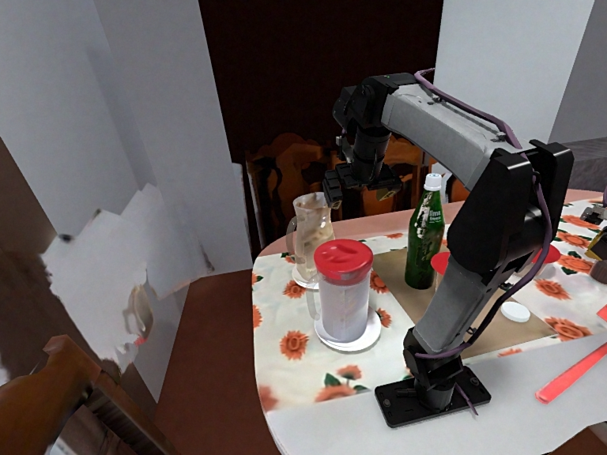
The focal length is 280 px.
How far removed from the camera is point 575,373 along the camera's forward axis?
0.543 metres

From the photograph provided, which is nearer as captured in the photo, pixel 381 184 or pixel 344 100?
pixel 344 100

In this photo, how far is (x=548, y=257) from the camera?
2.416 feet

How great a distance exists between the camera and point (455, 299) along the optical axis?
370mm

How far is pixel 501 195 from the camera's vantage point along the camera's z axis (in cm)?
25.8

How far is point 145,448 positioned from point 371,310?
22.14 inches

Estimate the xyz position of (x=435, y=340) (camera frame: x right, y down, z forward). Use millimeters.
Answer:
(200, 173, 426)

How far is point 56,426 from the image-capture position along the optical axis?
0.386 m

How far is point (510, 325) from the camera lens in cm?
65.3

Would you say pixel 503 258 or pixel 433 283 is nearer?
pixel 503 258

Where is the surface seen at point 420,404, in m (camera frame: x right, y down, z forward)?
(0.210, 0.319, 0.503)

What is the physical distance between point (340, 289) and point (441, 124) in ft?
1.164

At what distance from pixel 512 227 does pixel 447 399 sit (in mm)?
367

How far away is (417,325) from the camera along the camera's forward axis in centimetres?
45.7

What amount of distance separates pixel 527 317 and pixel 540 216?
50.3 cm

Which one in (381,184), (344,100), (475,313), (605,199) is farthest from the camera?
(605,199)

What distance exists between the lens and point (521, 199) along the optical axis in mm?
260

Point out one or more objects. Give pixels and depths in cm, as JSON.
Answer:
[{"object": "green glass bottle", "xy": [427, 236], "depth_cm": 68.6}, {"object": "white jar lid", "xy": [518, 310], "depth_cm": 67.7}, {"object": "red lidded pitcher", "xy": [343, 321], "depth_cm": 61.1}, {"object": "white saucer", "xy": [360, 343], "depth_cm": 63.8}]
